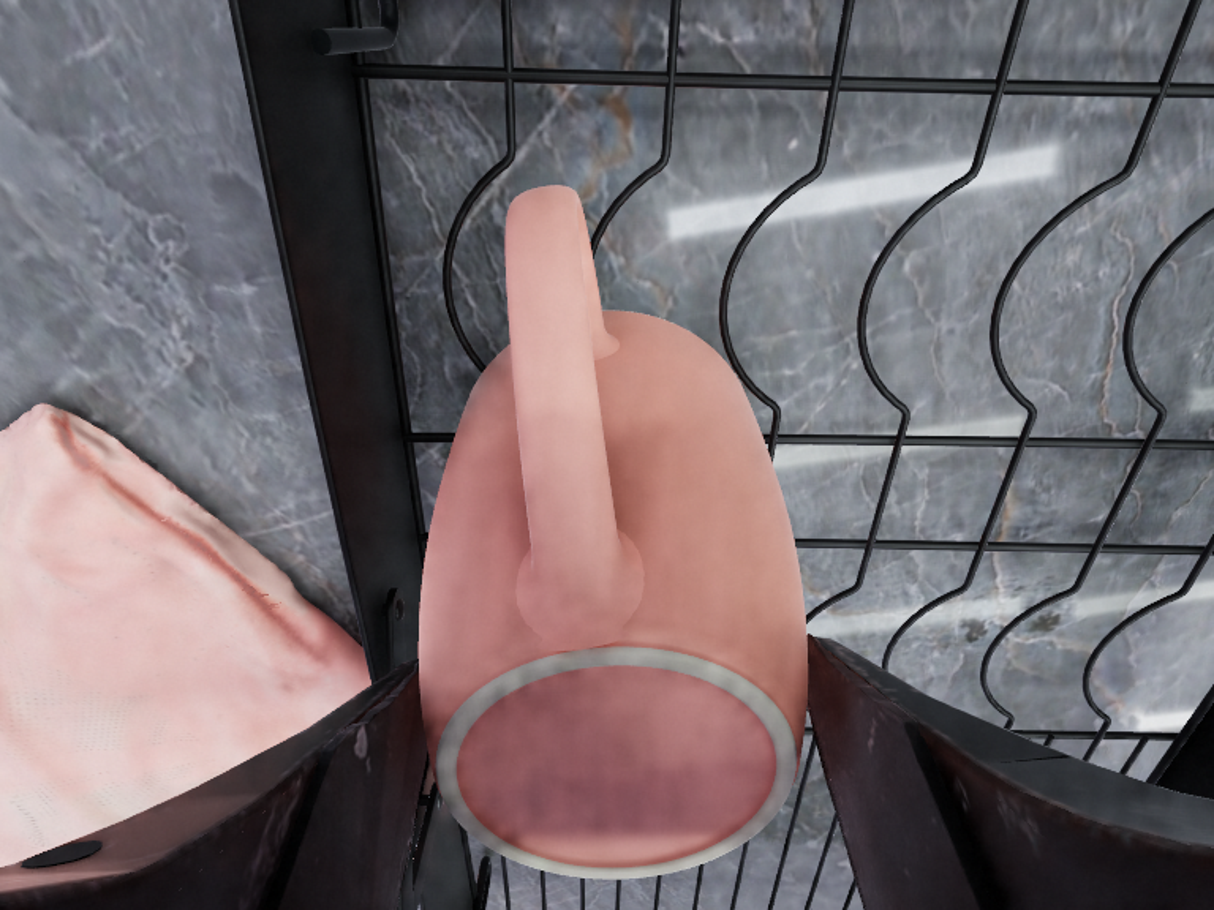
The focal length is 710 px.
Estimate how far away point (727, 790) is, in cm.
11.6
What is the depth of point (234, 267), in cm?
20.2
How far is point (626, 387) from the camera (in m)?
0.14
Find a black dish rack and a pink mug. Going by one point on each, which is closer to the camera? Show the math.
Black dish rack: pixel (320, 139), depth ≈ 13.9 cm
Pink mug: pixel (591, 555), depth ≈ 10.2 cm
Comparison: 10.2 < 13.9
Closer: pink mug
